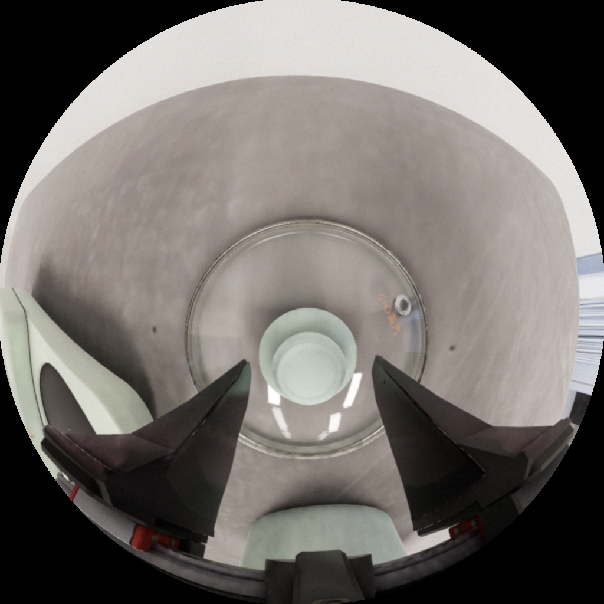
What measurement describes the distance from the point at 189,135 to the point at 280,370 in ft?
0.71

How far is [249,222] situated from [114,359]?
0.548 ft

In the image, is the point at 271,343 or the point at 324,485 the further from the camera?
the point at 324,485

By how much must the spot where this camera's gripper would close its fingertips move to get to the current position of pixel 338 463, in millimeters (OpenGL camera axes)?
(23, -90, -32)

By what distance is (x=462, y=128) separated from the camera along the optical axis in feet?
0.44

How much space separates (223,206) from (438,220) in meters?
0.16

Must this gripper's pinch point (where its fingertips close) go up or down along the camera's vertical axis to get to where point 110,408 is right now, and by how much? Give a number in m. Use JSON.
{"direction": "down", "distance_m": 0.031}

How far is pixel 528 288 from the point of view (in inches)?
5.01

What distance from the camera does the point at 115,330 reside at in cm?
12.9

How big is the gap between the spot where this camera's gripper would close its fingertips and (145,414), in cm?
11.9

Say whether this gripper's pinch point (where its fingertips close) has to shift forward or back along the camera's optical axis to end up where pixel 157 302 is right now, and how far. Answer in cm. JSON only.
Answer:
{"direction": "forward", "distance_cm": 3.7}

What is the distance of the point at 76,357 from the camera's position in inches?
3.44

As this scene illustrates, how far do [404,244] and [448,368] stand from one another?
9.9 cm

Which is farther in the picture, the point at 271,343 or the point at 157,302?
the point at 157,302

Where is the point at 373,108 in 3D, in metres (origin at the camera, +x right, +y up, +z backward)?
(0.070, 0.190, -0.135)

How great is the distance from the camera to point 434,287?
128 millimetres

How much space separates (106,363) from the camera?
0.421 ft

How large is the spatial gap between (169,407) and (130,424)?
4.6 centimetres

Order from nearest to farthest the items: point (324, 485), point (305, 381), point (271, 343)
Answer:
point (305, 381), point (271, 343), point (324, 485)

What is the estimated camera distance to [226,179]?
132 millimetres

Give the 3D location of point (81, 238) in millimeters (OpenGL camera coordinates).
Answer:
(-247, 71, -133)

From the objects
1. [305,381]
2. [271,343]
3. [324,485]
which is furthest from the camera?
[324,485]

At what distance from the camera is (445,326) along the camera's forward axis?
0.418ft

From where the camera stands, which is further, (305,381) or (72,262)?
(72,262)

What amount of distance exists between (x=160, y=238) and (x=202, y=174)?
0.196ft

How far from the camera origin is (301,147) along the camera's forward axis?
5.23 inches

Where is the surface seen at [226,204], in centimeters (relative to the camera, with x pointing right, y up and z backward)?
(-5.3, 6.9, -13.2)
